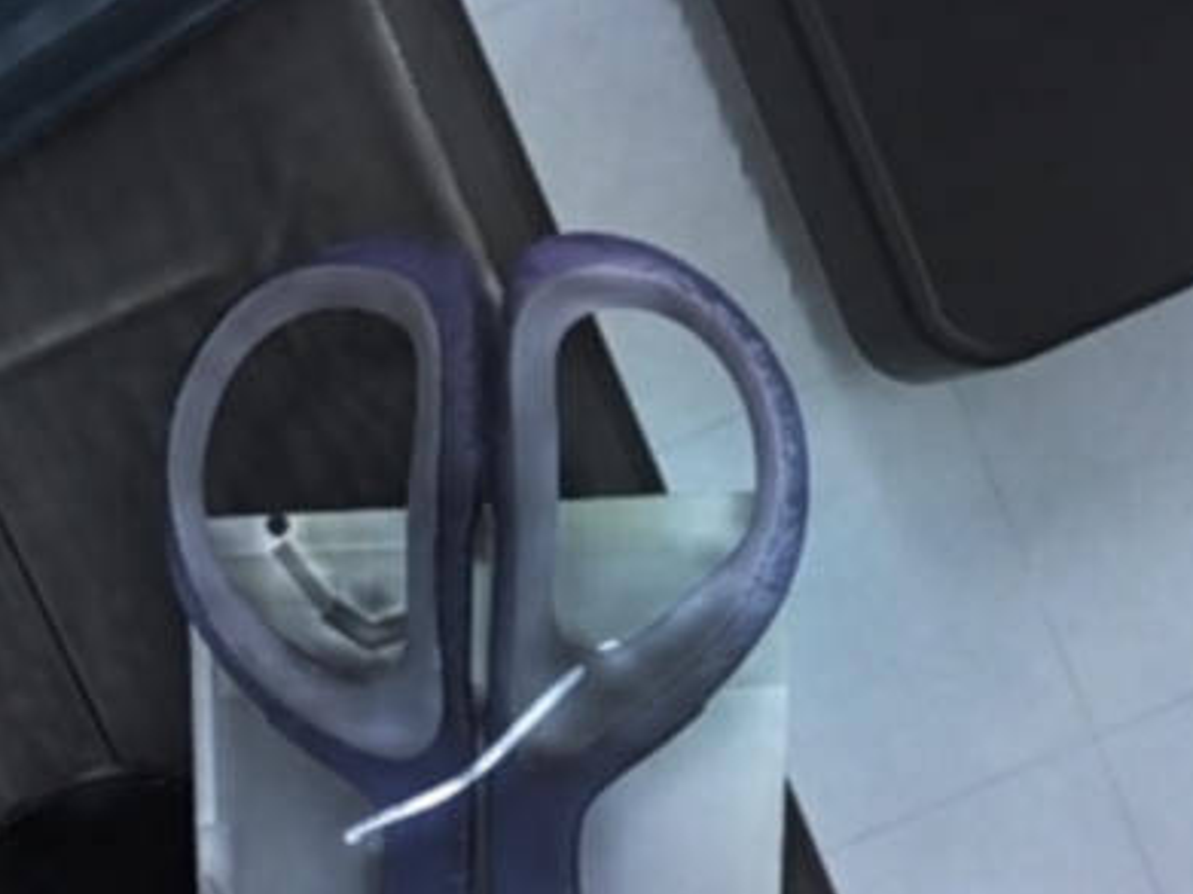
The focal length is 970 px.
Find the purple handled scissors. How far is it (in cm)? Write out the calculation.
Pixel: (428, 788)
Edge pixels: (192, 666), (789, 661)
Apparent size = sqrt((789 - 192)^2 + (666 - 661)^2) = 597 px
Physical size: about 7.3 cm
Distance = focal length * physical size / apparent size = 970 * 7.3 / 597 = 11.9 cm
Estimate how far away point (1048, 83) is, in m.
0.664
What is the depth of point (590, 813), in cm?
12.1
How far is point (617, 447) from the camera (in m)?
0.149
